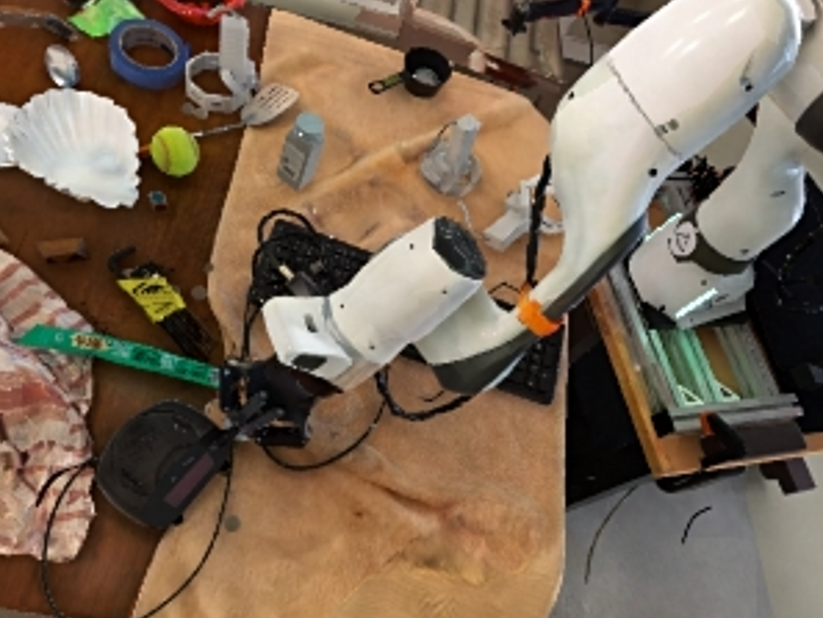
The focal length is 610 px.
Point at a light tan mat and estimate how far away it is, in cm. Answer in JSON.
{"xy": [436, 597], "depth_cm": 73.7}
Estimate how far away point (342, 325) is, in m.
0.56
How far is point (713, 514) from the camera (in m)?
1.85
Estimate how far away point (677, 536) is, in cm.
178.6
